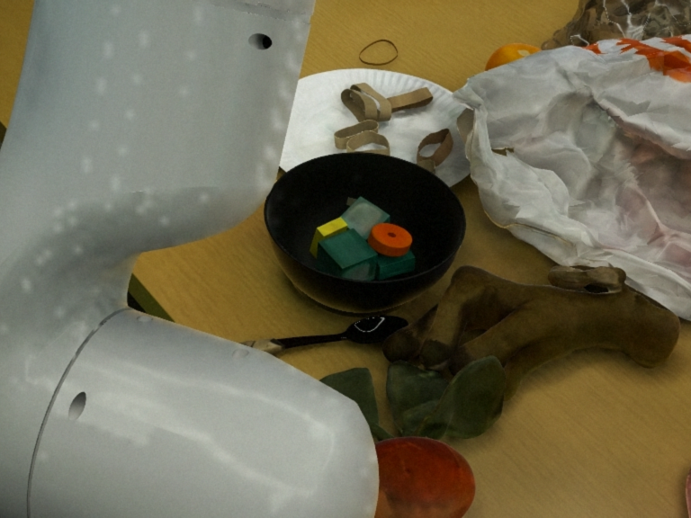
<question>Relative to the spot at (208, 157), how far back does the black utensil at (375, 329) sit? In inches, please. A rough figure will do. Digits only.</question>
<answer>20</answer>
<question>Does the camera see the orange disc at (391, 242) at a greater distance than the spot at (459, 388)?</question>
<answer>Yep</answer>
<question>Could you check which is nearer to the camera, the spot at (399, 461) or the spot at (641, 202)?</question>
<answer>spot at (399, 461)</answer>
